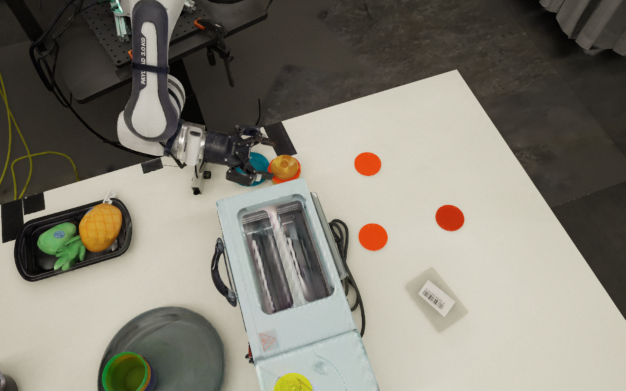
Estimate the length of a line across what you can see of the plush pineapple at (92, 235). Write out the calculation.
Real size ≈ 16.7 cm
Edge pixels: (66, 270), (115, 207)
Size in pixels = sqrt((115 - 66)^2 + (270 - 207)^2) = 80 px
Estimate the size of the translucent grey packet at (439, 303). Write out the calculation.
Real size ≈ 12.0 cm
Edge pixels: (418, 275), (454, 323)
Size in pixels = sqrt((454 - 418)^2 + (323 - 275)^2) = 60 px
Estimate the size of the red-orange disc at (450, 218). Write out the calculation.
Real size ≈ 6.8 cm
Edge pixels: (436, 211), (463, 224)
Size in pixels = sqrt((463 - 436)^2 + (224 - 211)^2) = 30 px
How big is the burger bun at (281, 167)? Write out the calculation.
Real size ≈ 6.4 cm
Edge pixels: (270, 167), (298, 167)
Size in pixels = 298 - 270 = 28 px
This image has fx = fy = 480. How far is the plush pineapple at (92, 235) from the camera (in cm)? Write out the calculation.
Distance from the camera = focal length * real size / size in pixels = 480 * 16.7 / 80 = 100.2 cm
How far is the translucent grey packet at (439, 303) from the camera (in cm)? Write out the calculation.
Distance from the camera = focal length * real size / size in pixels = 480 * 12.0 / 60 = 96.0 cm
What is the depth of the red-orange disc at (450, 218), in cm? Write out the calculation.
Distance from the camera = focal length * real size / size in pixels = 480 * 6.8 / 30 = 108.8 cm
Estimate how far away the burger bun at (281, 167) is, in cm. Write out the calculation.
Distance from the camera = focal length * real size / size in pixels = 480 * 6.4 / 28 = 109.7 cm
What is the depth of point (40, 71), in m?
1.431
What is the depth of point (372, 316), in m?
1.019
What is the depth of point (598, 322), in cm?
101.2
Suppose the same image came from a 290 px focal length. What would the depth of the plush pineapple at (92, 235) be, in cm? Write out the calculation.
Distance from the camera = focal length * real size / size in pixels = 290 * 16.7 / 80 = 60.5 cm
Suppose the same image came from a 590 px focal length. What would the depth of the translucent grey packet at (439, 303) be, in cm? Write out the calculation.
Distance from the camera = focal length * real size / size in pixels = 590 * 12.0 / 60 = 118.0 cm
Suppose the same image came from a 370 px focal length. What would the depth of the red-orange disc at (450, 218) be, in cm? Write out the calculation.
Distance from the camera = focal length * real size / size in pixels = 370 * 6.8 / 30 = 83.9 cm
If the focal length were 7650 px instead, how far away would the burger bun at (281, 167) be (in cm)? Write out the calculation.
Distance from the camera = focal length * real size / size in pixels = 7650 * 6.4 / 28 = 1748.6 cm
